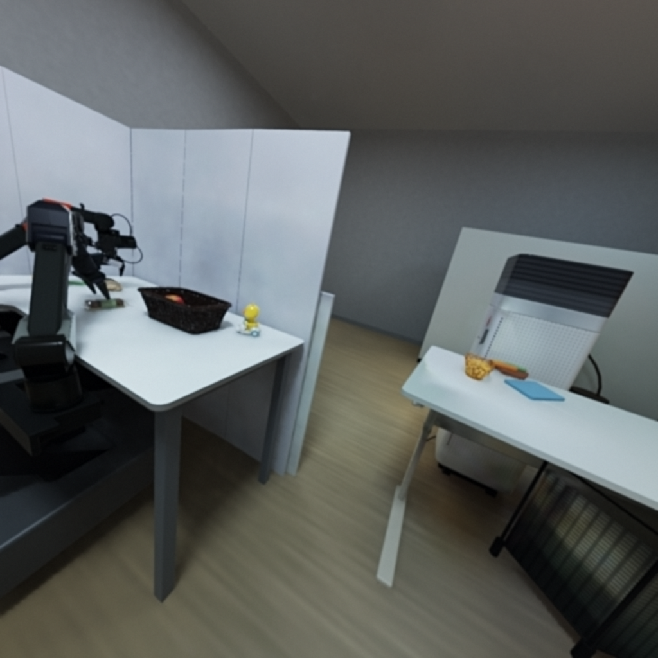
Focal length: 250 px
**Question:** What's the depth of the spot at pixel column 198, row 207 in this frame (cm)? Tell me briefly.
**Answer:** Somewhere near 114.3 cm.

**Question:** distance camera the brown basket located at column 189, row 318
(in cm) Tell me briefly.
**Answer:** Estimated at 81.6 cm.

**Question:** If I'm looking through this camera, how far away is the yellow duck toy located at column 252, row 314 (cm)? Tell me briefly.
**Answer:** Depth: 92.1 cm.

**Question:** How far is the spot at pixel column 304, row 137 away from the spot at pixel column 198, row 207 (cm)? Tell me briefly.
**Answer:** ~59.6 cm

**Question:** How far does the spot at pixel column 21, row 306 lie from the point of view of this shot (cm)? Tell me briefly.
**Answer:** 78.4 cm or so.

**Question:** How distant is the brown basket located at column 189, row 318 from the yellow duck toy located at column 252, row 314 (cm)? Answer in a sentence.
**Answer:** That's roughly 20.8 cm.

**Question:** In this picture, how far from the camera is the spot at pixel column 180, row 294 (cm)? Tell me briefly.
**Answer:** Looks like 102.9 cm.

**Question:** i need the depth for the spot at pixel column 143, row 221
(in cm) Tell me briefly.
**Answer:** 132.4 cm, roughly.

